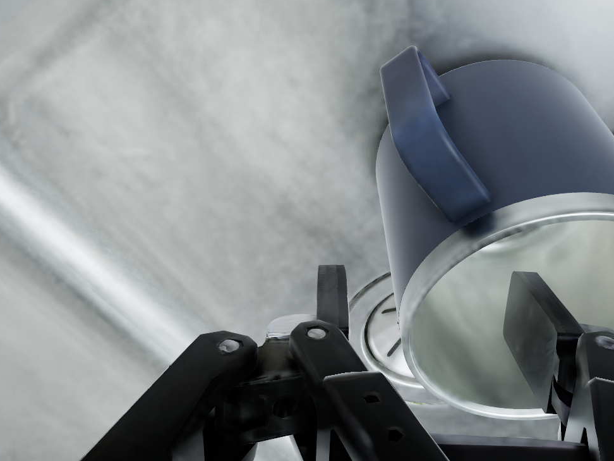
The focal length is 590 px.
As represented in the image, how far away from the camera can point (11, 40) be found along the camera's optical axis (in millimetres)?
215

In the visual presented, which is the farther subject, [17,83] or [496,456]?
[17,83]

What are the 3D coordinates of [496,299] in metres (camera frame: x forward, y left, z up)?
(0.242, -0.078, -0.028)

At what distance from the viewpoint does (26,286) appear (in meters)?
0.260

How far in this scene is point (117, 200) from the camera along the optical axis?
0.885 ft

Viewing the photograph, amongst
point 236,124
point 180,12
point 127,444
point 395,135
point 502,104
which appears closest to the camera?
point 127,444

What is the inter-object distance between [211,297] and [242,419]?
0.185m

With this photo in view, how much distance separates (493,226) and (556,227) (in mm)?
111

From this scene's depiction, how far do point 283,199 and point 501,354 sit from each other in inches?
4.51

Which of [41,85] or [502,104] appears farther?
[41,85]

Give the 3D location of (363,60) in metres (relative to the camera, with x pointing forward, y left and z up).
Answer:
(0.230, -0.022, 0.067)

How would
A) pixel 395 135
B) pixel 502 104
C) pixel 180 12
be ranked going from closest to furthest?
pixel 395 135 → pixel 502 104 → pixel 180 12

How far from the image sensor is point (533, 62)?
230 mm

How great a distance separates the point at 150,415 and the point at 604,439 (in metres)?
0.073

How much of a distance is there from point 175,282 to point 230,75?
115mm

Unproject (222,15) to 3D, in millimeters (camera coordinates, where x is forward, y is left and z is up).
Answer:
(220, 32, 81)

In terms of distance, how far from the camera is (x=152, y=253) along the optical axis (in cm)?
28.8

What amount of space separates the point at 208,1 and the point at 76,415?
0.588 ft

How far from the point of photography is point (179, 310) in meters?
0.307

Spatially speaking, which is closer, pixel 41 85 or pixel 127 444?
pixel 127 444

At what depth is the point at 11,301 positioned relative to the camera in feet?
0.820

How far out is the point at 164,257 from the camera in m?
0.289

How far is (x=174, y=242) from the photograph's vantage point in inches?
11.19
